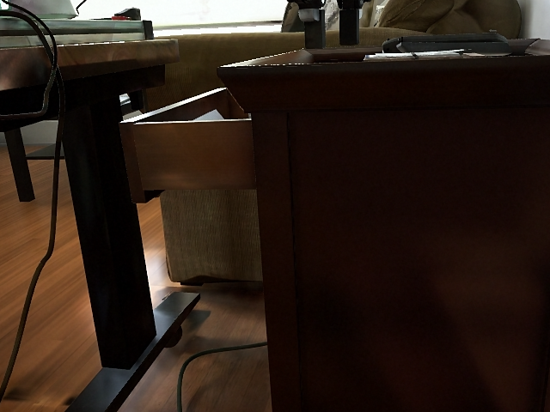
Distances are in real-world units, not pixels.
### How far off is point x=254, y=237 from point x=395, y=28? Use a full sentence.
The segment joining point x=395, y=28 and point x=254, y=237 has a length of 0.65 m.

### Could you tell me how far apart point x=12, y=359 and point x=9, y=320 really are? Use a full sentence.
A string stretched from point x=12, y=359 to point x=9, y=320 would measure 0.73 m.

### Determine whether point x=395, y=337 is positioned farther from the camera than point x=395, y=28.
No

### What is the distance between the camera and point x=254, y=237? Tell me briefly.
Point x=254, y=237 is at a depth of 1.42 m.

### For the log: distance between point x=329, y=351 and point x=292, y=12? Tell me briefly.
The estimated distance from point x=292, y=12 to point x=329, y=351 is 2.05 m.

### Which is closest to the camera between point x=329, y=351 and point x=9, y=320? Use a full sentence.
Of point x=329, y=351 and point x=9, y=320, the one in front from the camera's view is point x=329, y=351.

### What's the distance from my viewpoint to point x=292, y=12? Tell me briefly.
Point x=292, y=12 appears at a camera distance of 2.38 m.

### Can you tell how far point x=12, y=359 is from the camera? Tell me briefly.
Measured from the camera, point x=12, y=359 is 0.80 m away.

